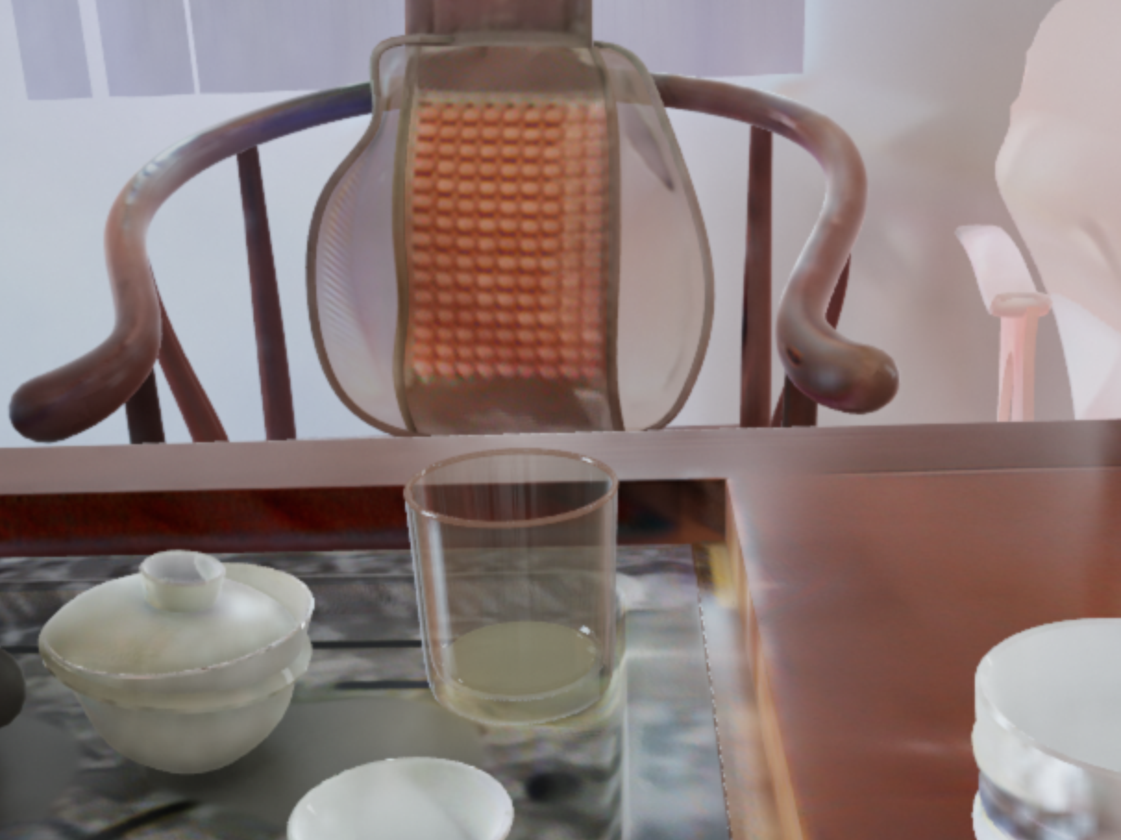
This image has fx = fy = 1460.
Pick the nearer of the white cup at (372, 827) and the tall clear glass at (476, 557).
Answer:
The white cup
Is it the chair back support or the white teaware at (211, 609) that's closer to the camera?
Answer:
The white teaware
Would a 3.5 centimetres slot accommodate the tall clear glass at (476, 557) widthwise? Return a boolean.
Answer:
False
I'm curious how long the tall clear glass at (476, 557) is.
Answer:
11.1 centimetres
